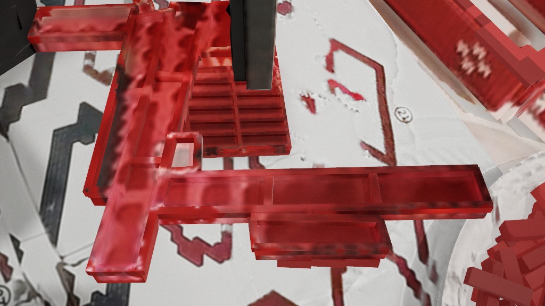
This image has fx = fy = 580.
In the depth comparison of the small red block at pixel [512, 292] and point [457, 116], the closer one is the small red block at pixel [512, 292].
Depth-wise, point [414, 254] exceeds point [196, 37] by 103 mm.
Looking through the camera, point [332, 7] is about 262 mm away.
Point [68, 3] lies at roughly 240 mm from the camera.
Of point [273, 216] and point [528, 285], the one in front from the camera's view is point [273, 216].
